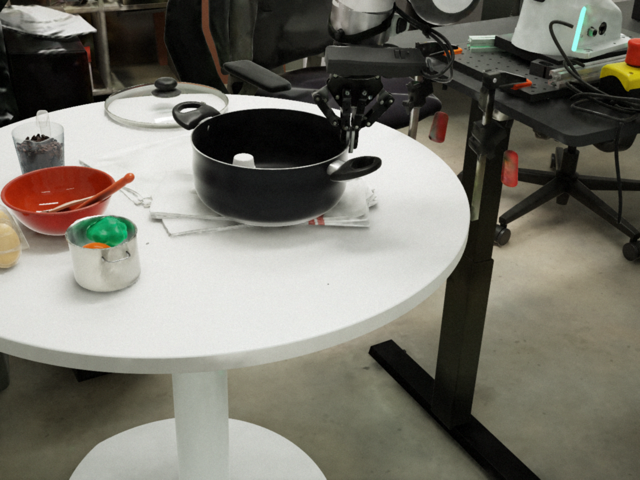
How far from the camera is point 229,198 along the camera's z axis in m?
1.198

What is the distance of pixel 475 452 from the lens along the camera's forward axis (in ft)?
5.899

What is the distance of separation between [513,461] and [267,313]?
93.8cm

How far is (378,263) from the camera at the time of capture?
116.7 centimetres

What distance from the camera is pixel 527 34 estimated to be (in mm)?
1471

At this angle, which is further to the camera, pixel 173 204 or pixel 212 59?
pixel 212 59

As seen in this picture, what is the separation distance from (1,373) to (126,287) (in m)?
1.015

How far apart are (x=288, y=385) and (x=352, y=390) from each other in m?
0.155

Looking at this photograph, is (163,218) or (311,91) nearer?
(163,218)

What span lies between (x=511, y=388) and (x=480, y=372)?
8.8 cm

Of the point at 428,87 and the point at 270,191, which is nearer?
the point at 270,191

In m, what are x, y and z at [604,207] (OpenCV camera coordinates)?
(0.902, -0.102, 2.639)

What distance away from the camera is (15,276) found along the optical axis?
3.645 feet

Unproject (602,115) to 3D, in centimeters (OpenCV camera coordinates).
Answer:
(43.5, -19.2, 128.5)

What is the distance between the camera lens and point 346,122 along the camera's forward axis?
4.112 ft

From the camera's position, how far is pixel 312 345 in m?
1.018

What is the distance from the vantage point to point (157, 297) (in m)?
1.077
